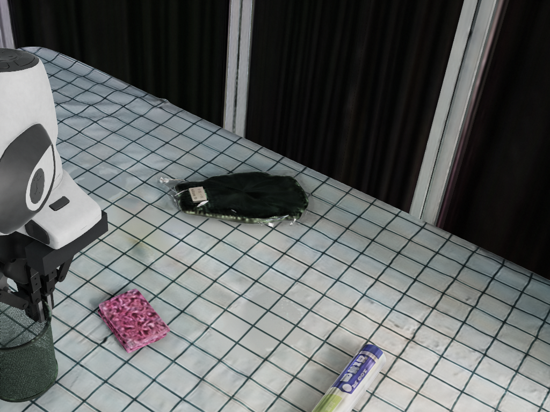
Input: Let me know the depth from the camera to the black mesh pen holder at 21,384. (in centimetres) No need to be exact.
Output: 88
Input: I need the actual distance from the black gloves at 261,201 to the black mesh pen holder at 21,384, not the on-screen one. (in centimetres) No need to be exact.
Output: 50
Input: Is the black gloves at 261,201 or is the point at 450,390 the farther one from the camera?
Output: black gloves at 261,201
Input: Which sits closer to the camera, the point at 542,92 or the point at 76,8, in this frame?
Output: point at 542,92
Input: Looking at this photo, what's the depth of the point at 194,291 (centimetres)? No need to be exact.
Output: 110
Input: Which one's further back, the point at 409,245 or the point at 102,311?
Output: point at 409,245
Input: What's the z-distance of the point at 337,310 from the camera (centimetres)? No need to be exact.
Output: 109
